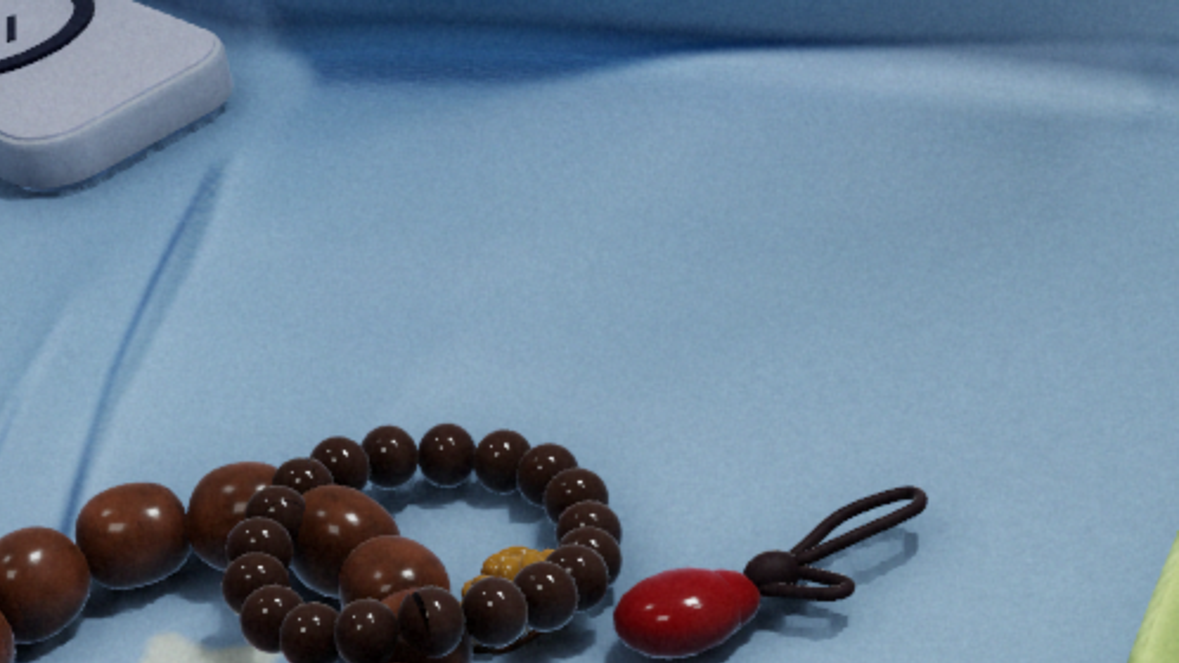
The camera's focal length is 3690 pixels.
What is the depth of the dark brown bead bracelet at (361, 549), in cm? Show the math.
Actual size ≈ 5.9 cm
Opposite edges: (225, 573), (610, 507)
Size in pixels = √((610 − 225)² + (573 − 507)²) = 391 px
Distance = focal length × actual size / size in pixels = 3690 × 5.9 / 391 = 55.7 cm
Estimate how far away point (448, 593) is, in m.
0.52
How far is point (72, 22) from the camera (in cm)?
72.3
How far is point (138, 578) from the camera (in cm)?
57.1
